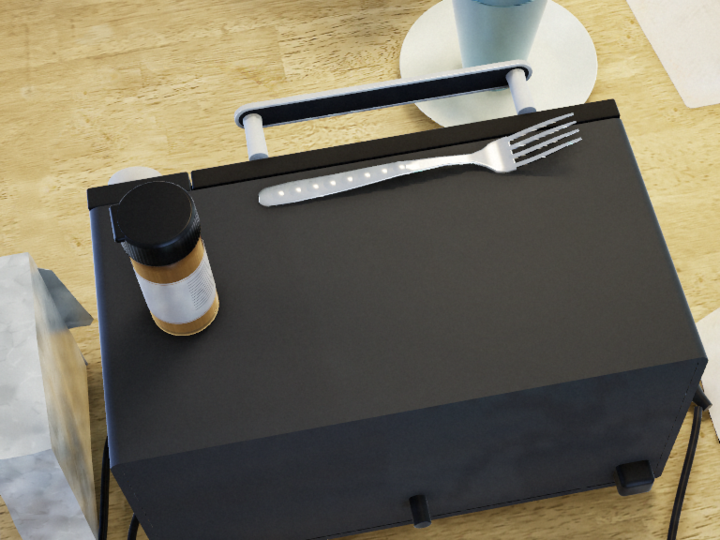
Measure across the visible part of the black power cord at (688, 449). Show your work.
Actual size ≈ 10.3 cm
Opposite edges: (669, 523), (704, 393)
Size in pixels = √((704 − 669)² + (523 − 393)²) = 135 px
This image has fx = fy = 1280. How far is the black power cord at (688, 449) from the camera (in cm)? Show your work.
Distance = focal length × actual size / size in pixels = 1280 × 10.3 / 135 = 97.7 cm
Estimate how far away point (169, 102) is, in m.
1.133
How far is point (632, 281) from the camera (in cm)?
78.3
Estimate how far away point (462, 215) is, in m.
0.813
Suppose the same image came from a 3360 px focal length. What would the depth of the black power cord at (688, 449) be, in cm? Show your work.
Distance = focal length × actual size / size in pixels = 3360 × 10.3 / 135 = 256.4 cm
